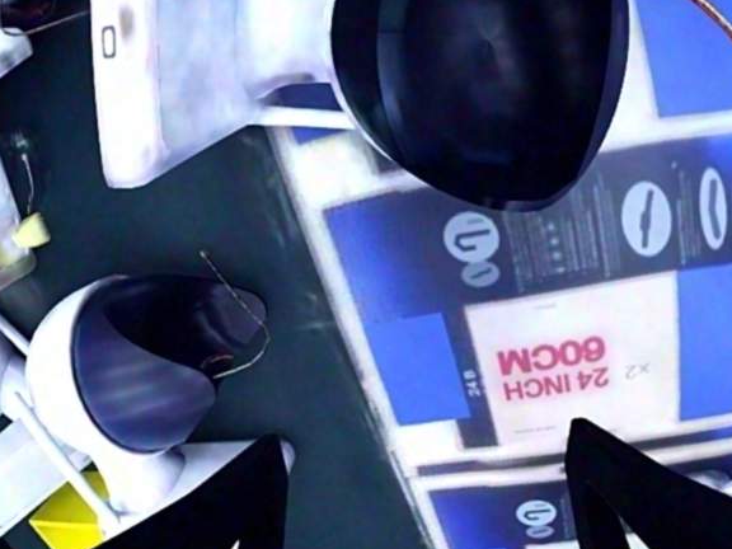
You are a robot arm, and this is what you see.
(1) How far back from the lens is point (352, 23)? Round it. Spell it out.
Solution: Seventeen centimetres
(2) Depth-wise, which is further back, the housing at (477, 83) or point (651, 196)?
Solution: Point (651, 196)
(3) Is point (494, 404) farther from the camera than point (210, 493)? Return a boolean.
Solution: True
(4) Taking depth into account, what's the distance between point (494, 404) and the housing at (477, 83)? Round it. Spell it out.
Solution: Twenty-three centimetres
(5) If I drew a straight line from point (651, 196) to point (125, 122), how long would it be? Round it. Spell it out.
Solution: Twenty-five centimetres
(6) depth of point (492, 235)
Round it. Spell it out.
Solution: Thirty centimetres
